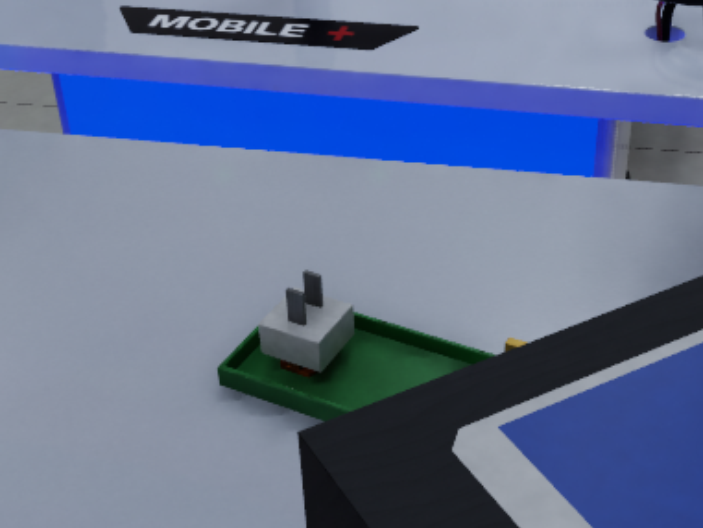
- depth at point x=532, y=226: 21.0 inches.
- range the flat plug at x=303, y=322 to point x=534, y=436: 9.2 inches.
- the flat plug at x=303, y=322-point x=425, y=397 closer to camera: Point x=425, y=397.
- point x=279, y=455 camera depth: 16.6 inches.
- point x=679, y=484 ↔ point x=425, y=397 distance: 1.9 inches.
